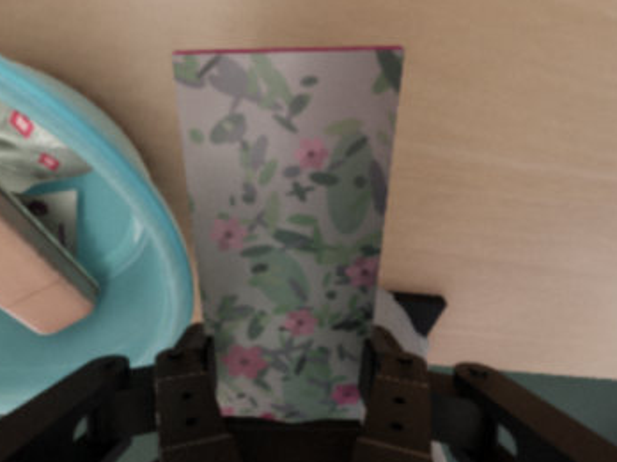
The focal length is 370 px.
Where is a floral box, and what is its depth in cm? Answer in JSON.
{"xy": [252, 112], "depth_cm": 9.4}
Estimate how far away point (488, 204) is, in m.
0.274
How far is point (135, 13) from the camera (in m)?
0.192
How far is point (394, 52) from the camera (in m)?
0.087
